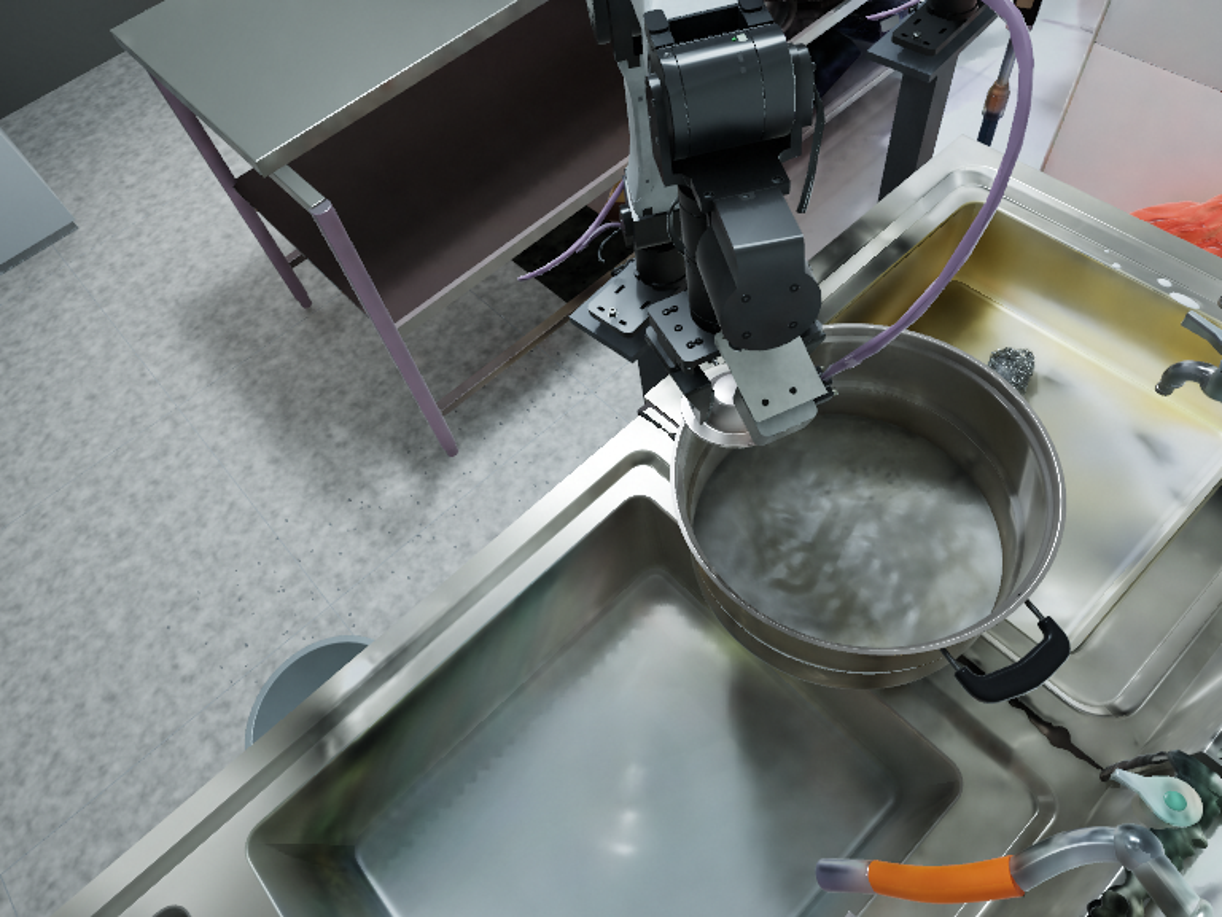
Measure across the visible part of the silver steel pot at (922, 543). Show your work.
Physical size ≈ 30.6 cm
Edge pixels: (714, 613), (1062, 472)
Size in the image = sqrt((1062 - 714)^2 + (613 - 472)^2) = 375 px
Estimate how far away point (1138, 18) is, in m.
1.286
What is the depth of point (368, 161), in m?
1.977
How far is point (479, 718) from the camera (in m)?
0.898
